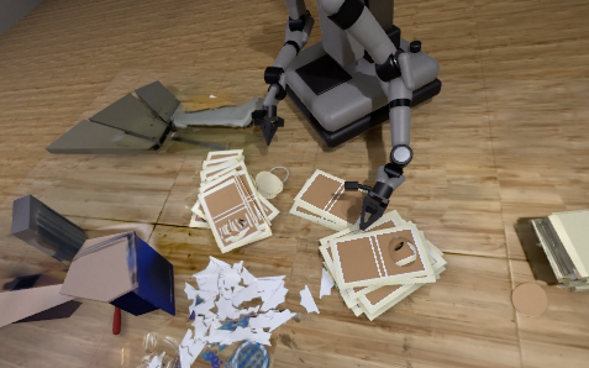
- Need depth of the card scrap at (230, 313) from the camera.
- about 41.1 inches
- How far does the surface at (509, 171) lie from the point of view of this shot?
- about 45.4 inches
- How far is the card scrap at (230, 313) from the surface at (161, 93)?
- about 50.7 inches
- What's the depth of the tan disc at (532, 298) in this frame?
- about 36.2 inches
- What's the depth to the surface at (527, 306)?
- about 35.8 inches
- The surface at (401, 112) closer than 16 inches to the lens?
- no
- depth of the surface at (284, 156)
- about 55.0 inches
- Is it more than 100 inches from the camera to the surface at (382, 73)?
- no
